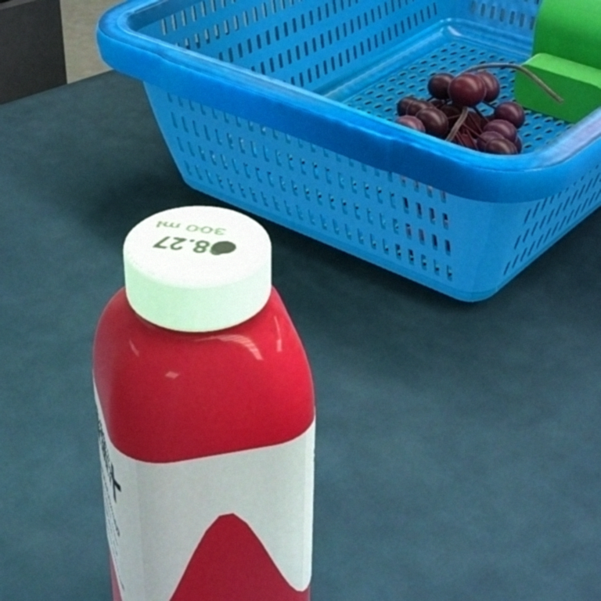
1. What is the Euclidean distance between the spot at <43, 540> and the grapes at <491, 130>?
Options: 36.9cm | 15.3cm | 23.8cm
36.9cm
2. What's the distance between the spot at <318, 573> and the blue basket at <482, 235>?
Options: 18.4cm | 9.6cm
18.4cm
3. What distance separates the grapes at <491, 130> from the camera?
Options: 47.8cm | 126.9cm | 29.3cm | 77.9cm
77.9cm
